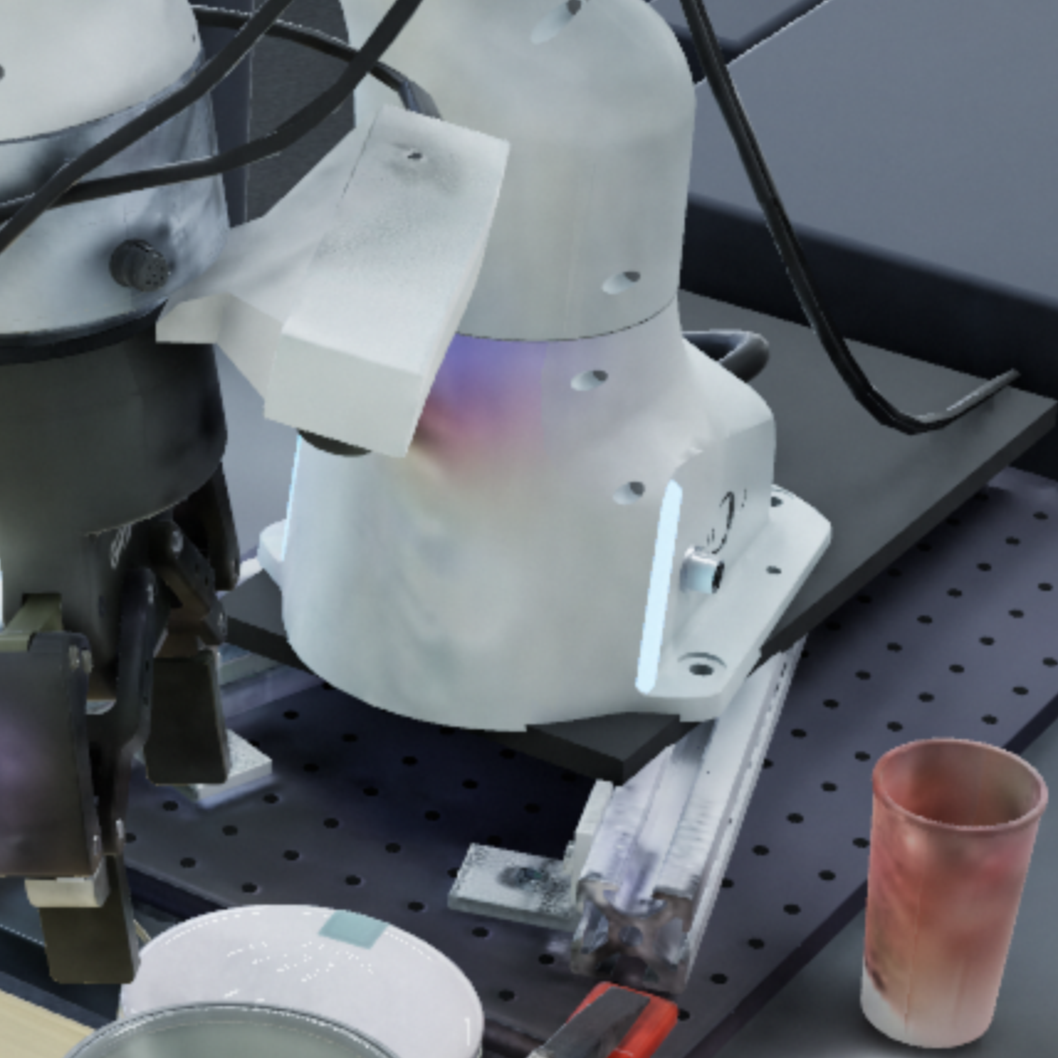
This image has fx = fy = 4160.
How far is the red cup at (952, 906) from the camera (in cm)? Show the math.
Actual span ≈ 10.0 cm
Opposite edges: (945, 1047), (962, 739)
Span in pixels = √((962 - 945)² + (1047 - 739)²) = 308 px
Depth = focal length · actual span / span in pixels = 4160 · 10.0 / 308 = 135.1 cm
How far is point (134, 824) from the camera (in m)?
1.452
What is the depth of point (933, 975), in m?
1.342
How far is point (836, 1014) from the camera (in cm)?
137.8
